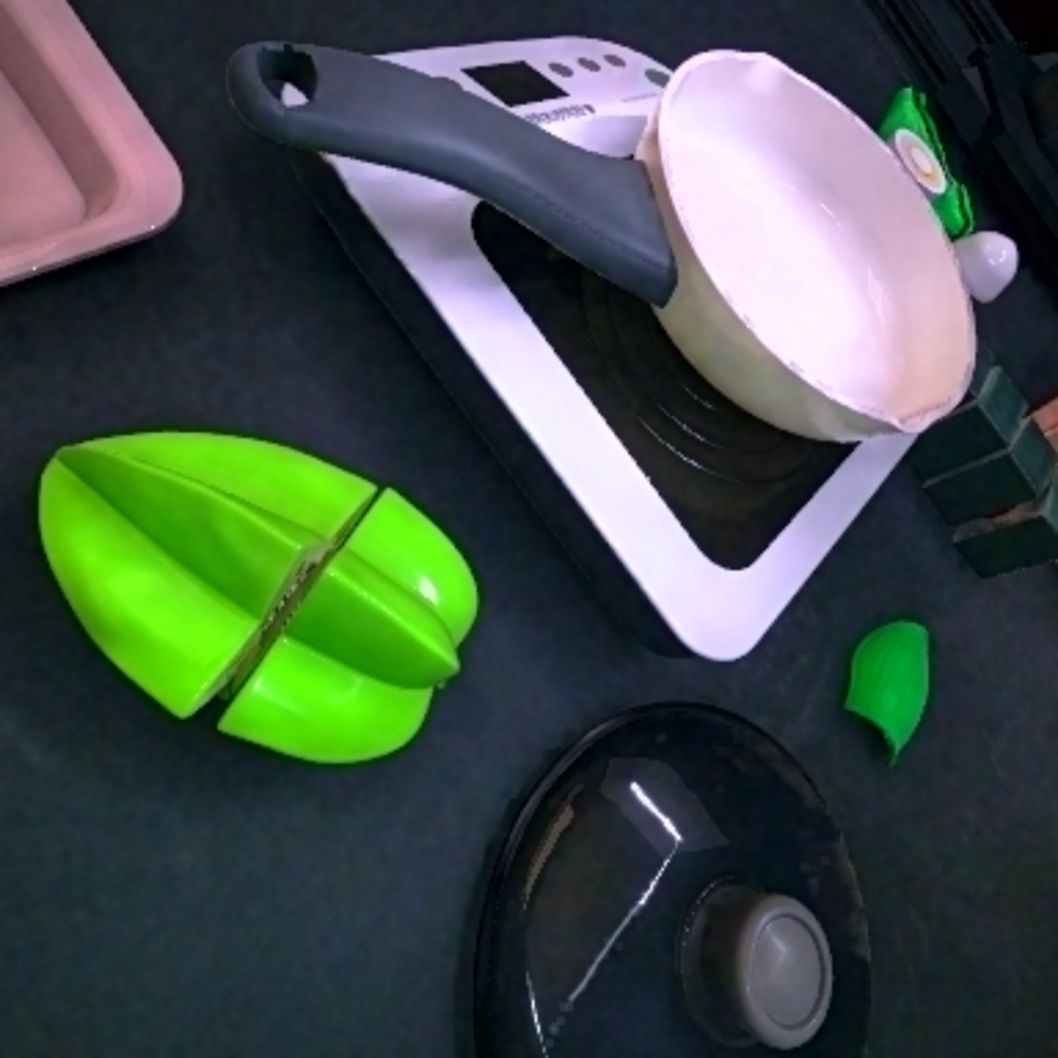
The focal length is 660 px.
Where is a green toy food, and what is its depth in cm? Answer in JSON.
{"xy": [194, 530], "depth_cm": 10.3}
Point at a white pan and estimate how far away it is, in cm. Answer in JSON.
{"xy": [880, 318], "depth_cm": 22.1}
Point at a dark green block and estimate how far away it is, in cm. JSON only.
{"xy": [957, 436], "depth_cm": 26.6}
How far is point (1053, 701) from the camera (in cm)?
28.3
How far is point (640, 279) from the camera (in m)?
0.152
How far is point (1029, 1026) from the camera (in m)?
0.212
